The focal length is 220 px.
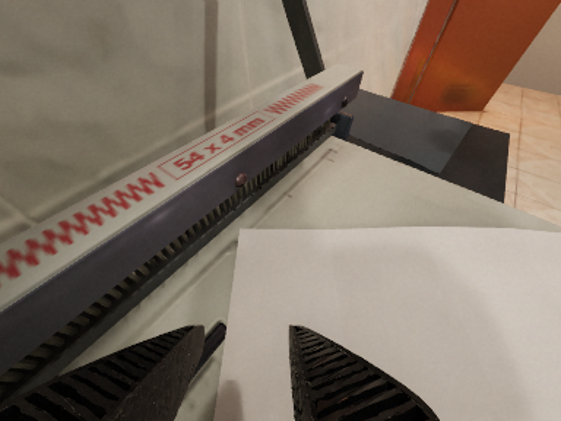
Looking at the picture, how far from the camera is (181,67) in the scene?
274mm

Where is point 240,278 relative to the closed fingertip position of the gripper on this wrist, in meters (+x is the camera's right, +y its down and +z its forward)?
(-0.014, -0.005, 0.059)

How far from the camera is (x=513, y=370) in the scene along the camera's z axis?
0.390ft

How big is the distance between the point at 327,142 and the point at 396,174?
8.5 centimetres

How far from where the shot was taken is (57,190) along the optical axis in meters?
0.230

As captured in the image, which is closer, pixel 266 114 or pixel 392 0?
pixel 266 114

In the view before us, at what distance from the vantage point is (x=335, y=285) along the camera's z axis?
15.0 cm

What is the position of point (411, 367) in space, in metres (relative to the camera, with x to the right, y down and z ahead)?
(0.071, 0.085, 0.120)

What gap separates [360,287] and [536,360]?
0.098 metres

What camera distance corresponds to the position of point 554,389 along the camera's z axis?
0.379ft

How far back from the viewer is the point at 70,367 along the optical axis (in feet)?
0.392

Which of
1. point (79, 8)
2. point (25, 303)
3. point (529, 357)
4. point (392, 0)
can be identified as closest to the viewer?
point (25, 303)

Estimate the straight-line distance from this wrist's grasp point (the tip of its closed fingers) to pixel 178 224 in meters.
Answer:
0.063

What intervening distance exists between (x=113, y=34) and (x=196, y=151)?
190 millimetres

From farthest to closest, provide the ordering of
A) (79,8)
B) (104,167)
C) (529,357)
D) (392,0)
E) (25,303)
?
(392,0) > (104,167) > (79,8) > (529,357) > (25,303)

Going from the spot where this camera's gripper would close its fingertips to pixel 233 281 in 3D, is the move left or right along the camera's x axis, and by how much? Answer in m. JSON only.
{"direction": "left", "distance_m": 0.019}

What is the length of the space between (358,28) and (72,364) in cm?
82.6

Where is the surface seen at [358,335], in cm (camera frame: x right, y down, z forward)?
(4.6, 7.4, 13.1)

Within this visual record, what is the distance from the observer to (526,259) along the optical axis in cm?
16.1

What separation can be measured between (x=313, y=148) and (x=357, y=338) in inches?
7.11

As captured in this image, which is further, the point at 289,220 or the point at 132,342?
the point at 289,220

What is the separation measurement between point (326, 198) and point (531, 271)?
0.499 feet

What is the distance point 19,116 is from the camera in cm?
18.5

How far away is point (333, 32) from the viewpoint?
515 millimetres

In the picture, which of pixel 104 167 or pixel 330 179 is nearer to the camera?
pixel 330 179

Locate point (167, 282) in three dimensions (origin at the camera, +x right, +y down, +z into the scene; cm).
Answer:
(-7.7, 4.9, 15.0)

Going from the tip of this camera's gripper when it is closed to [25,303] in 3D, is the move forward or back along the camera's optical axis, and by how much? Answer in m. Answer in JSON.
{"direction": "back", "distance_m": 0.018}
